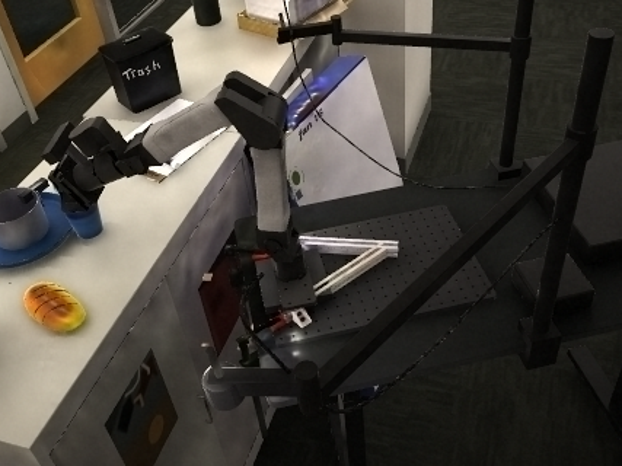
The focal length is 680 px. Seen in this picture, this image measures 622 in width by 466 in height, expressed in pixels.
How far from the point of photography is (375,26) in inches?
110.25

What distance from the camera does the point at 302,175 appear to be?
1.851 m

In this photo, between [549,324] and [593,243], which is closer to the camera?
[549,324]

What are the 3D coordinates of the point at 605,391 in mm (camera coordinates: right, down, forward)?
(944, 507, 2183)

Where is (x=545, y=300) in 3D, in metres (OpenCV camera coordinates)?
(0.419, 0.121, 1.216)

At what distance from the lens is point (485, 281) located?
140.4 centimetres

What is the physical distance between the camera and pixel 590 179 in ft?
5.061

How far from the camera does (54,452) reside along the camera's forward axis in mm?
1170

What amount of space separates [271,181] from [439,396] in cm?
136.8

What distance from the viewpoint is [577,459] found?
2.112m

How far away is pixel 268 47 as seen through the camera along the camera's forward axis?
6.803 feet

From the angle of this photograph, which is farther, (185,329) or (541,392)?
(541,392)

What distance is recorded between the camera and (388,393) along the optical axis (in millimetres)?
2352

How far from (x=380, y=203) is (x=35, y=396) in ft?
2.853

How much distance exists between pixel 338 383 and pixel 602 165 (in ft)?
3.653

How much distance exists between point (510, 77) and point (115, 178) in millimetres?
874

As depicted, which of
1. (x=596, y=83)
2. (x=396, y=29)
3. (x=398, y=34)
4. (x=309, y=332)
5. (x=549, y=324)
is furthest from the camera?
(x=396, y=29)

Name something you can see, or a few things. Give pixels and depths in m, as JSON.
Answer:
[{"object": "shallow cardboard box", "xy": [245, 22], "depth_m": 2.154}, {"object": "grey round pot", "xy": [21, 223], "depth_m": 1.418}, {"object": "black trash bin", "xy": [136, 61], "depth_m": 1.765}]
